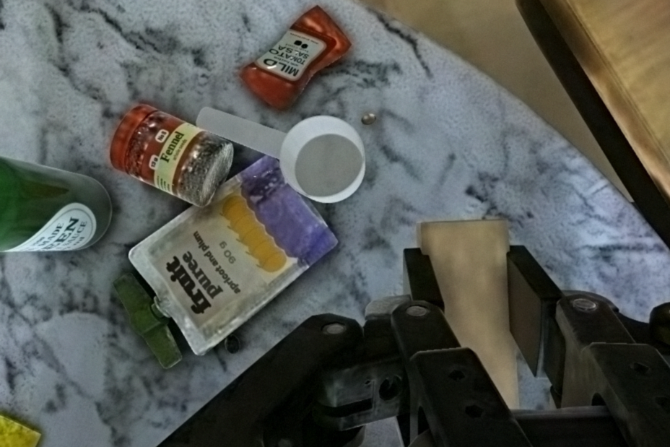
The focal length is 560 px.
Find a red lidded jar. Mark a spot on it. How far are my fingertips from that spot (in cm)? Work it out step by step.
Where the fingertips would meet: at (461, 276), depth ≈ 16.8 cm
Red lidded jar: at (195, 169), depth ≈ 31.3 cm
Forward = object depth - fingertip depth = 31.3 - 16.8 = 14.5 cm
Right of the fingertips ≈ -12.6 cm
Down from the fingertips ≈ -3.5 cm
Distance = √(forward² + right² + down²) = √(14.5² + (-12.6)² + (-3.5)²) = 19.5 cm
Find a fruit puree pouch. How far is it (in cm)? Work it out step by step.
Pixel: (188, 263)
Edges: (191, 205), (268, 302)
Apparent size = √((268 - 191)² + (302 - 205)²) = 124 px
True size ≈ 7.6 cm
Distance from the camera = focal length × true size / apparent size = 560 × 7.6 / 124 = 34.3 cm
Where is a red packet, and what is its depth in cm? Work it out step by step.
Pixel: (315, 52)
Edges: (258, 95), (333, 20)
Apparent size = √((333 - 258)² + (95 - 20)²) = 106 px
True size ≈ 6.9 cm
Distance from the camera = focal length × true size / apparent size = 560 × 6.9 / 106 = 36.5 cm
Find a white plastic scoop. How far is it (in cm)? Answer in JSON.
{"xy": [329, 165], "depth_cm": 35.6}
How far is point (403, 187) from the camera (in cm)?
35.6
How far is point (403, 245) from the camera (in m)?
0.352
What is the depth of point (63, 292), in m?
0.350
